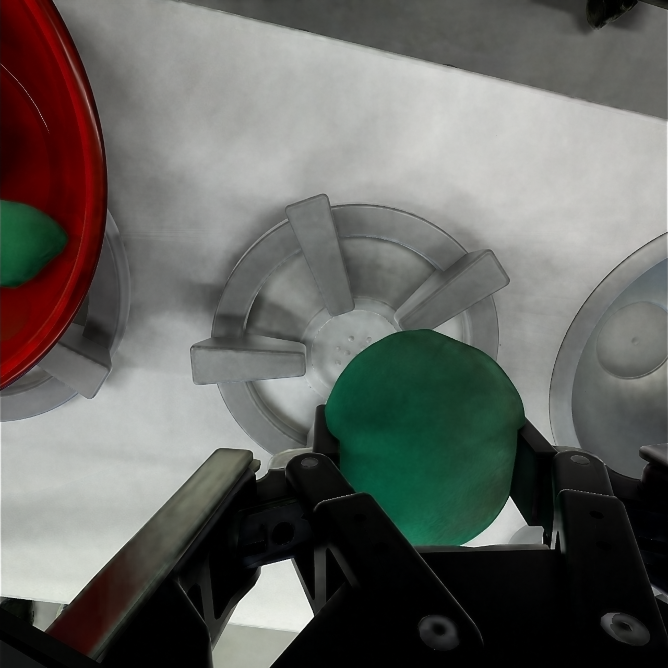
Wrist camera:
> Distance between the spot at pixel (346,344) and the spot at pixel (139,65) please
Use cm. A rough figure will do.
14 centimetres
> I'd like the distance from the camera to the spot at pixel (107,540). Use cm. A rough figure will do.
27 centimetres
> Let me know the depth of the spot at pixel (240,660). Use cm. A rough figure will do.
86 centimetres
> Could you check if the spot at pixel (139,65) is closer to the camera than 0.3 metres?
yes
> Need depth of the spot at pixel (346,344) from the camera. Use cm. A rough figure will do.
22 centimetres
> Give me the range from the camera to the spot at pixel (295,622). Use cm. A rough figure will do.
29 centimetres
